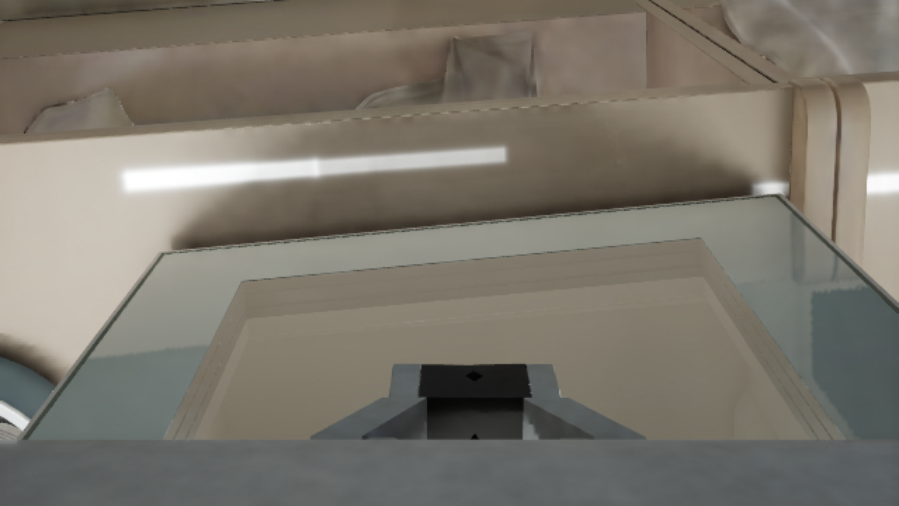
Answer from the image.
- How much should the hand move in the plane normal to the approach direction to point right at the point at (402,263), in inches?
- 1.2 inches to the left / 3.7 inches down
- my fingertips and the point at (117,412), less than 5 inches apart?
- nope
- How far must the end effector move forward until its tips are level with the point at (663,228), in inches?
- ~15.3 inches
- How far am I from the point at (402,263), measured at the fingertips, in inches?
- ~15.1 inches
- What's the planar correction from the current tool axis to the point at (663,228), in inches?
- 4.5 inches to the right / 3.1 inches down
